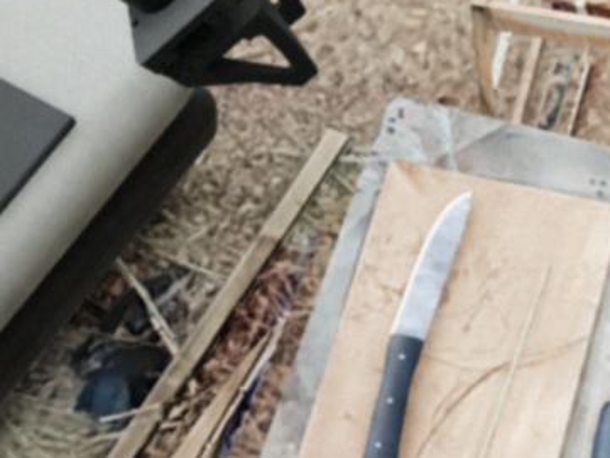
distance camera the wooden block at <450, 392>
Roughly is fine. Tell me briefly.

Close to 217 centimetres.

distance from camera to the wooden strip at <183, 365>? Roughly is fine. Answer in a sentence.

That's 242 centimetres.

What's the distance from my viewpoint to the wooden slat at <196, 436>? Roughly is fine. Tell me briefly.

238 centimetres, roughly.

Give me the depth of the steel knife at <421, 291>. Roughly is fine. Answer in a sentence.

That's 220 centimetres.

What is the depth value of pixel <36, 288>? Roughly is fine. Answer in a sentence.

Its depth is about 234 centimetres.

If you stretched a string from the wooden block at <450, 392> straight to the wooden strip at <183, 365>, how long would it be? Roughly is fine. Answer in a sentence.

I get 33 centimetres.

